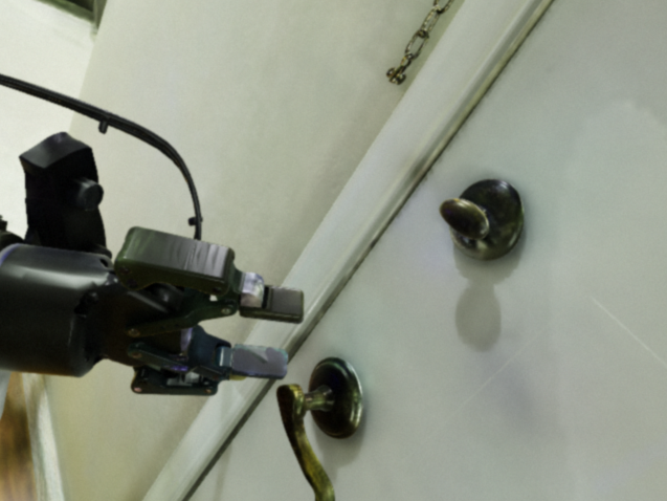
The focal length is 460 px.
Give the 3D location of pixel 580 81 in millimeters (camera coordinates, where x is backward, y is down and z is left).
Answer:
(-273, -102, -149)

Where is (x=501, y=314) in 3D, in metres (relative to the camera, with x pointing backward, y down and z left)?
(-0.299, 0.042, -0.110)

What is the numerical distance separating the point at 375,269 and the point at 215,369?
0.15 meters

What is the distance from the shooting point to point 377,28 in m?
0.40

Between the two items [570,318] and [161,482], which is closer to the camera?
[570,318]

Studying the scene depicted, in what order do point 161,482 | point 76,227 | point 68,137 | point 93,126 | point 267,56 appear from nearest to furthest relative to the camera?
point 68,137, point 76,227, point 267,56, point 161,482, point 93,126

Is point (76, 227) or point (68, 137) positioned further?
point (76, 227)

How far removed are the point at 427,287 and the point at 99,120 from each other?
0.967 ft

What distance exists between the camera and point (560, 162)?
0.28 meters

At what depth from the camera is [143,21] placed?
2.588 feet

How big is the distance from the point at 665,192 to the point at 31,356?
350 millimetres

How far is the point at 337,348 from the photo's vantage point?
403 millimetres

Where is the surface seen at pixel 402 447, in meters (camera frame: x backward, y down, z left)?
(-0.347, 0.149, -0.053)

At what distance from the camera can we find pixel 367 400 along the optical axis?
375 millimetres

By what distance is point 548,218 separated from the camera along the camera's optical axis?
28.1 centimetres

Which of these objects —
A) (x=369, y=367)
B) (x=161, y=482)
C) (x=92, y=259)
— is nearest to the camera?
(x=92, y=259)

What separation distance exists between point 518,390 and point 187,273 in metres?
0.21

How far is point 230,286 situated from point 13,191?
5.992ft

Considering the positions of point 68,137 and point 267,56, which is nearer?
point 68,137

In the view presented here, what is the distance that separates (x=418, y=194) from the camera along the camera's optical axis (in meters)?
0.35

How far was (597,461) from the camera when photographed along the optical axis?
25.4cm

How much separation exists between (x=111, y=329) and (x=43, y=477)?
98.2 cm

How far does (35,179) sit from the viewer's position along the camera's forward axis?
284 millimetres
